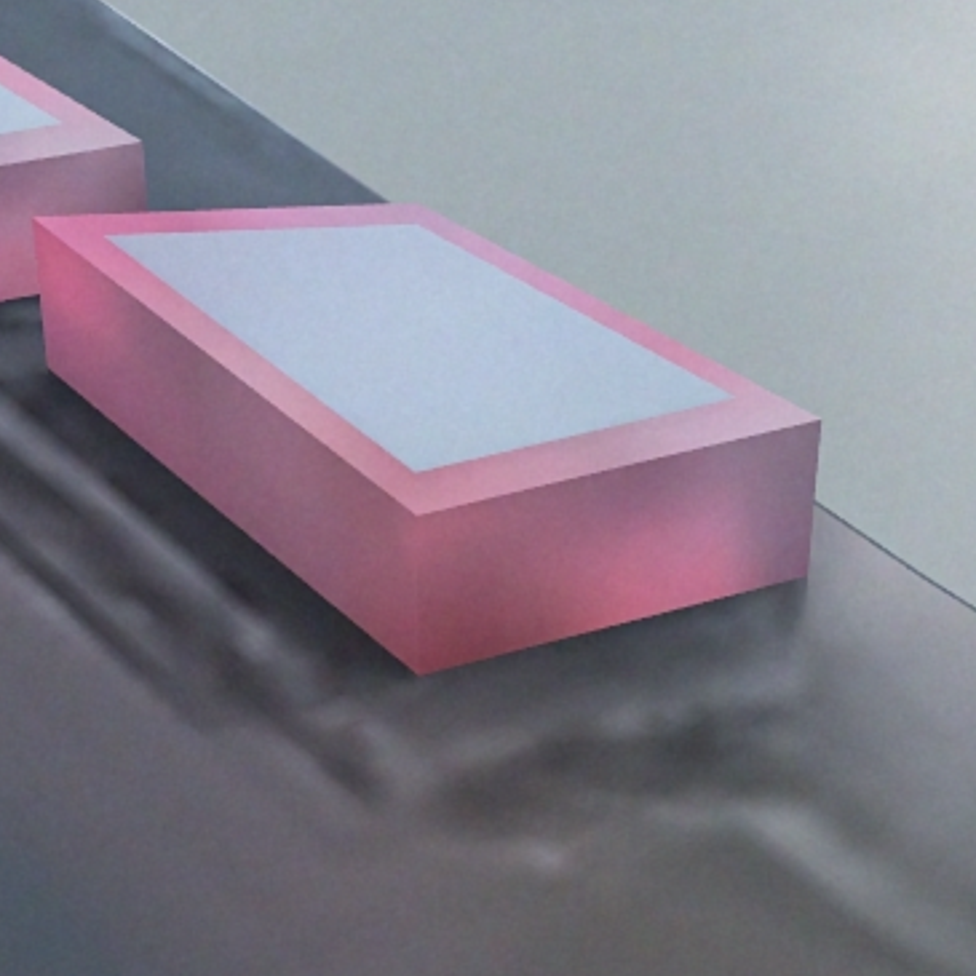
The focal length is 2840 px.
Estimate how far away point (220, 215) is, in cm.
45.9
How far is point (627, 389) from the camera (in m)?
0.419
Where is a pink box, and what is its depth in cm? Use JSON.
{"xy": [544, 426], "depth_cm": 41.2}
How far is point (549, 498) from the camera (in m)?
0.403
